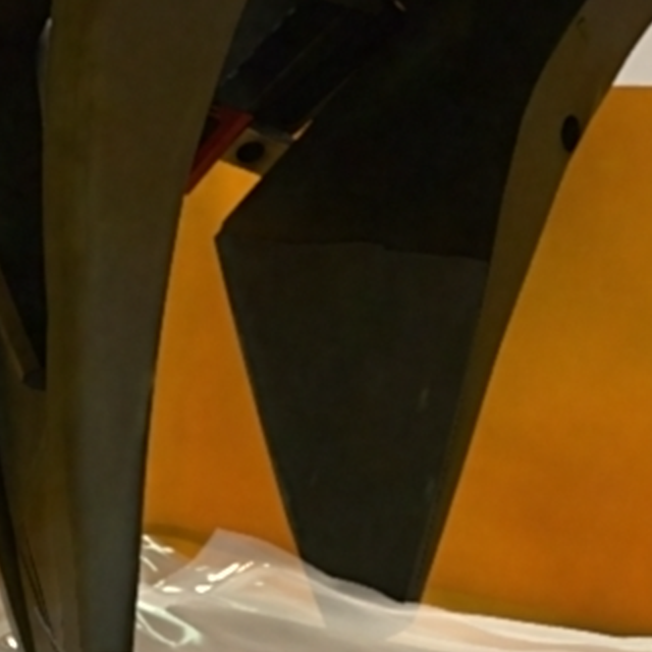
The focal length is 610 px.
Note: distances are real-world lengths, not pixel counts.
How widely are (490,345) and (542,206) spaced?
0.069 feet

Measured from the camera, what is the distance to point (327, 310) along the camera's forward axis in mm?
87

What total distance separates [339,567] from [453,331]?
36mm

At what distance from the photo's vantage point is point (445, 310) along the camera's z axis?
73 mm

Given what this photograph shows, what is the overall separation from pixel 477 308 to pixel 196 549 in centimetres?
11.6

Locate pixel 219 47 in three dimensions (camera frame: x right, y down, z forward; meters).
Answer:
(-0.008, -0.020, 0.040)

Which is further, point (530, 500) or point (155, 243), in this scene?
point (530, 500)

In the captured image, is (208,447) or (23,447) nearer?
(23,447)

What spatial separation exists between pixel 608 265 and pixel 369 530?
8.0 cm

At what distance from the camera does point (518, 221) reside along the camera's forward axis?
0.07m

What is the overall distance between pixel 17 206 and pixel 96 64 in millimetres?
21

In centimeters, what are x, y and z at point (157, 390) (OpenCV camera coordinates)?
(-4.9, 1.7, 17.1)

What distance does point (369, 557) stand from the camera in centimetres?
7.4

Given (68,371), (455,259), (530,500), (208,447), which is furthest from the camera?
(208,447)

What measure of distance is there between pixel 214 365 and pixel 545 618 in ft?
0.36

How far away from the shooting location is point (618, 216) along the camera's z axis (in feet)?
0.39

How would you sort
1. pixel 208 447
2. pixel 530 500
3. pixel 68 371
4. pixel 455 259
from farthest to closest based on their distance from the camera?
pixel 208 447, pixel 530 500, pixel 455 259, pixel 68 371

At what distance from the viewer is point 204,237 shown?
7.01 inches

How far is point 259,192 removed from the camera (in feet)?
0.34

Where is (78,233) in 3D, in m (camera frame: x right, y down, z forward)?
(-0.015, -0.006, 0.035)

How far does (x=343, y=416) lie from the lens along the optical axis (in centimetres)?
8.1

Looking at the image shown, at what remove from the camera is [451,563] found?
0.12 metres
